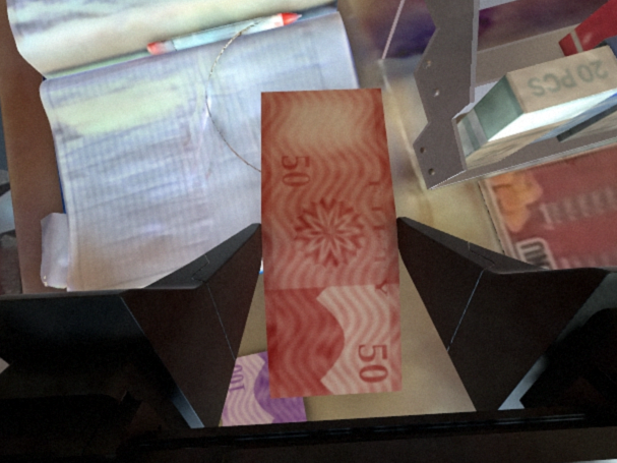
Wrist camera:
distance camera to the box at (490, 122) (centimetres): 12.6
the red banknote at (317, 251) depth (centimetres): 10.9
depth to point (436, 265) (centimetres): 7.9
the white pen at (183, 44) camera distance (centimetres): 19.8
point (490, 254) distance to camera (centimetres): 6.7
